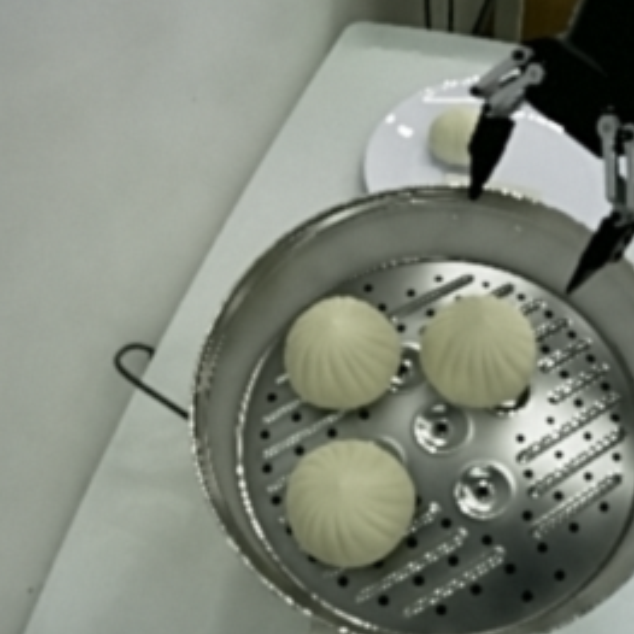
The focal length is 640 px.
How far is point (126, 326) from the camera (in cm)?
60.3
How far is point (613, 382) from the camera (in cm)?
42.0
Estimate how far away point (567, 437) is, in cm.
40.5
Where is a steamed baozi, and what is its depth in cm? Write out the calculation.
Pixel: (345, 374)
Endpoints: (285, 353), (400, 353)
Size in the image = 400 - 285 = 115 px
Actual size ≈ 7.5 cm
Depth = focal length × actual size / size in the image = 640 × 7.5 / 115 = 41.7 cm
